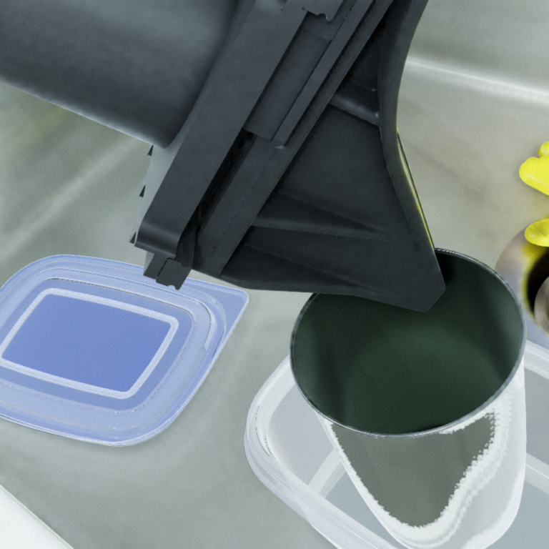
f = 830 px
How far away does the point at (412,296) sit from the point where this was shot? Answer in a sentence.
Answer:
The point at (412,296) lies at roughly 0.261 m from the camera.
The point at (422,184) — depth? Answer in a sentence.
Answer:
Relative to the camera, the point at (422,184) sits at a depth of 0.516 m.
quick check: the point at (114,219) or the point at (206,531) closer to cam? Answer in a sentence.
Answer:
Between the point at (114,219) and the point at (206,531), the lens is nearest to the point at (206,531).
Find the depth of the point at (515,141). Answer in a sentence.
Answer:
The range from the camera to the point at (515,141) is 0.517 m.
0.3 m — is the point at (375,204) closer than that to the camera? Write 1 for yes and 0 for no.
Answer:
1
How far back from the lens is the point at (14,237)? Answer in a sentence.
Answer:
In this image, the depth of the point at (14,237) is roughly 0.560 m.
